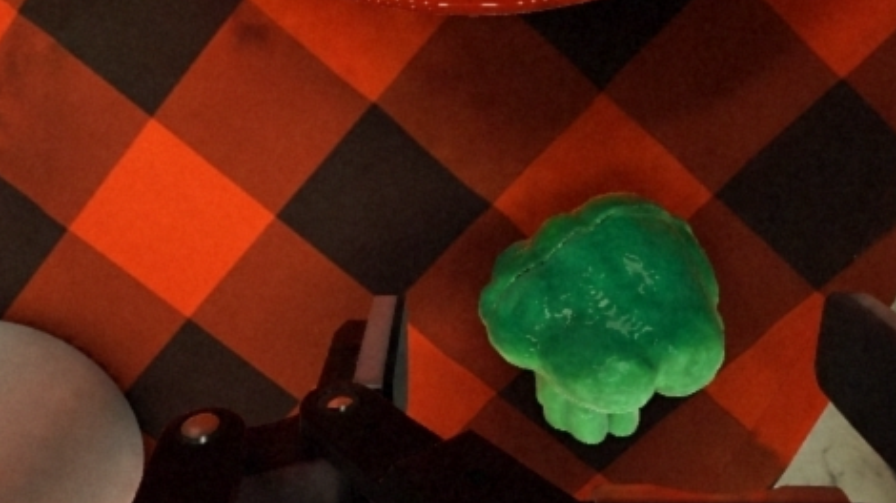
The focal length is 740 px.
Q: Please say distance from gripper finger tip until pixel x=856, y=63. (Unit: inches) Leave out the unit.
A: 3.5
